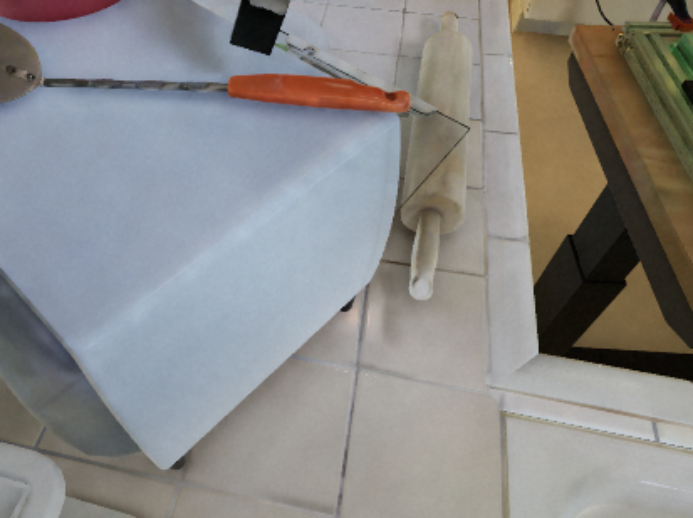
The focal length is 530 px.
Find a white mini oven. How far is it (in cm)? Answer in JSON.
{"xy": [166, 275], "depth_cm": 23.5}
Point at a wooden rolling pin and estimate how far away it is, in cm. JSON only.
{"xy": [427, 217], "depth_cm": 47.3}
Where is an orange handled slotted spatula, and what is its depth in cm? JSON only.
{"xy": [4, 81], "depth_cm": 31.1}
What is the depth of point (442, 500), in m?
0.36
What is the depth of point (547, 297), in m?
1.04
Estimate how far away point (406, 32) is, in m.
0.72
